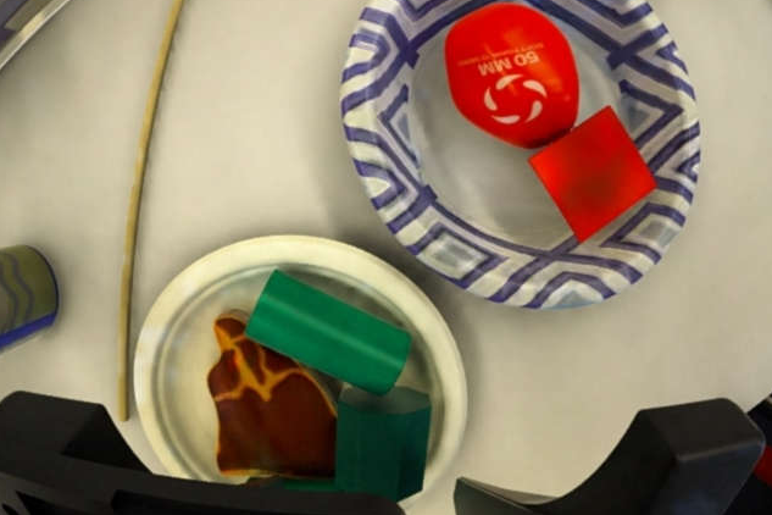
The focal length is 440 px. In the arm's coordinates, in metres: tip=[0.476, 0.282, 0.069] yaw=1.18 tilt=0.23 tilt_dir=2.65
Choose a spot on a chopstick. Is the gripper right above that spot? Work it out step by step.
Chopstick: pixel (132, 237)
Where the gripper would land: (369, 469)
Gap right in the image ≈ -0.107 m
Gap up in the image ≈ 0.088 m
Image right, in the arm's axes = (cos(yaw), sin(yaw)) = (cos(1.18), sin(1.18)) = (0.381, 0.925)
Image up, in the arm's axes = (-sin(yaw), cos(yaw)) = (-0.925, 0.381)
Move = gap right × image right + gap up × image up = -0.107 × (0.381, 0.925) + 0.088 × (-0.925, 0.381) = (-0.122, -0.065) m
Goal = tip + move = (0.476, 0.282) + (-0.122, -0.065) = (0.354, 0.217) m
Length of the move = √((-0.122)² + (-0.065)²) = 0.138 m
Lined up (within 0.02 m)? 0.138 ≥ 0.02, so no
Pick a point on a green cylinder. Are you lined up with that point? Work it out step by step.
Green cylinder: pixel (386, 350)
Where the gripper would land: (369, 469)
Gap right in the image ≈ 0.006 m
Gap up in the image ≈ 0.046 m
Image right, in the arm's axes = (cos(yaw), sin(yaw)) = (cos(1.18), sin(1.18)) = (0.381, 0.925)
Image up, in the arm's axes = (-sin(yaw), cos(yaw)) = (-0.925, 0.381)
Move = gap right × image right + gap up × image up = 0.006 × (0.381, 0.925) + 0.046 × (-0.925, 0.381) = (-0.040, 0.023) m
Goal = tip + move = (0.476, 0.282) + (-0.040, 0.023) = (0.436, 0.305) m
Length of the move = √((-0.040)² + 0.023²) = 0.046 m
Lined up (within 0.02 m)? 0.046 ≥ 0.02, so no
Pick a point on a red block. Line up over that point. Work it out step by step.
Red block: pixel (609, 176)
Where the gripper would land: (369, 469)
Gap right in the image ≈ 0.088 m
Gap up in the image ≈ 0.114 m
Image right, in the arm's axes = (cos(yaw), sin(yaw)) = (cos(1.18), sin(1.18)) = (0.381, 0.925)
Image up, in the arm's axes = (-sin(yaw), cos(yaw)) = (-0.925, 0.381)
Move = gap right × image right + gap up × image up = 0.088 × (0.381, 0.925) + 0.114 × (-0.925, 0.381) = (-0.072, 0.125) m
Goal = tip + move = (0.476, 0.282) + (-0.072, 0.125) = (0.404, 0.407) m
Length of the move = √((-0.072)² + 0.125²) = 0.144 m
Lined up to begin with (within 0.02 m)? 0.144 ≥ 0.02, so no
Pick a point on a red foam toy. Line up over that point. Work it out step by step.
Red foam toy: pixel (517, 89)
Where the gripper would land: (369, 469)
Gap right in the image ≈ 0.048 m
Gap up in the image ≈ 0.140 m
Image right, in the arm's axes = (cos(yaw), sin(yaw)) = (cos(1.18), sin(1.18)) = (0.381, 0.925)
Image up, in the arm's axes = (-sin(yaw), cos(yaw)) = (-0.925, 0.381)
Move = gap right × image right + gap up × image up = 0.048 × (0.381, 0.925) + 0.140 × (-0.925, 0.381) = (-0.111, 0.098) m
Goal = tip + move = (0.476, 0.282) + (-0.111, 0.098) = (0.365, 0.380) m
Length of the move = √((-0.111)² + 0.098²) = 0.148 m
Lined up to begin with (within 0.02 m)? 0.148 ≥ 0.02, so no
